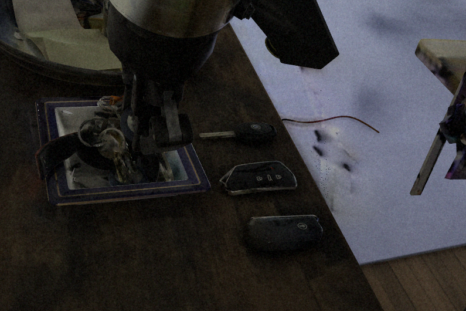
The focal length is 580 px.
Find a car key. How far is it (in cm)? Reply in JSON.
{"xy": [279, 239], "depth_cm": 50.7}
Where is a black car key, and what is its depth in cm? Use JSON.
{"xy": [267, 129], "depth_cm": 65.0}
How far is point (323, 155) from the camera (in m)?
1.979
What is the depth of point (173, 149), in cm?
44.2
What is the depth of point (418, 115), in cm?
232.4
